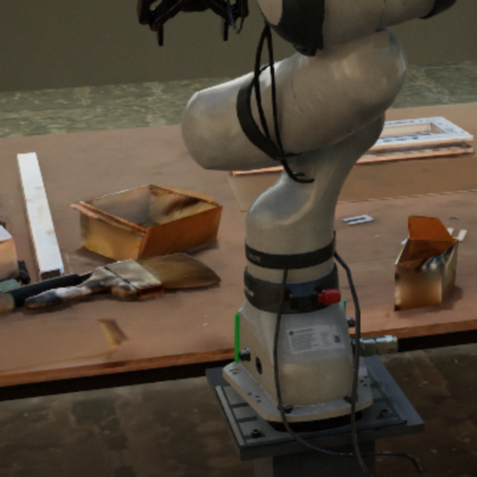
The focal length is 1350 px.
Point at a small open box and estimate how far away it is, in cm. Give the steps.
Position in the image: (102, 225)
Opposite edges: (80, 239), (221, 204)
Apparent size = √((221 − 80)² + (239 − 204)²) = 145 px
True size ≈ 24.3 cm
Distance = focal length × true size ÷ apparent size = 1350 × 24.3 ÷ 145 = 226.2 cm
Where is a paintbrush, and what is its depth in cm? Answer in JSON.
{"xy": [155, 278], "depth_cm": 212.2}
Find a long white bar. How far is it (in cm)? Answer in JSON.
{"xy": [43, 239], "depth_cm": 228.1}
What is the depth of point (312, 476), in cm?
171.4
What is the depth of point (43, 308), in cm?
205.0
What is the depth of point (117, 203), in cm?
232.1
